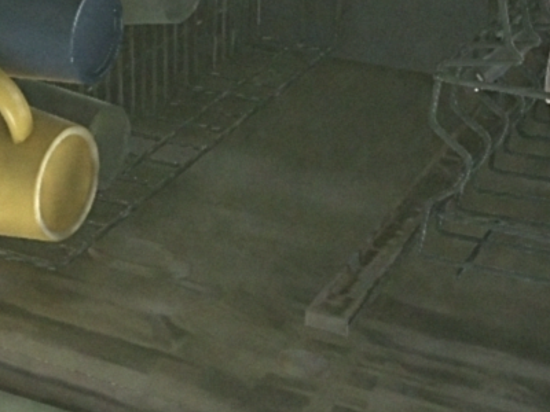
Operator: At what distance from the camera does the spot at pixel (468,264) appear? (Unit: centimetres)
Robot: 64.3 cm
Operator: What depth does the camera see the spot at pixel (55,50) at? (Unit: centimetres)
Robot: 64.6 cm
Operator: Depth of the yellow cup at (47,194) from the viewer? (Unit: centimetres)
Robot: 64.8 cm
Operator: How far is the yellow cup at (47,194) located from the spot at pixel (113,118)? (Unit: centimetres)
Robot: 11.4 cm
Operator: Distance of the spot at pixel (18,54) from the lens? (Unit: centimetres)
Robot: 65.6 cm
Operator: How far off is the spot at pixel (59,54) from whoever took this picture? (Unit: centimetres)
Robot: 64.7 cm
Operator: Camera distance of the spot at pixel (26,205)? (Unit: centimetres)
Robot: 63.5 cm
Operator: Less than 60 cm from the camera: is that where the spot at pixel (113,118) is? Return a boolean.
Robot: false
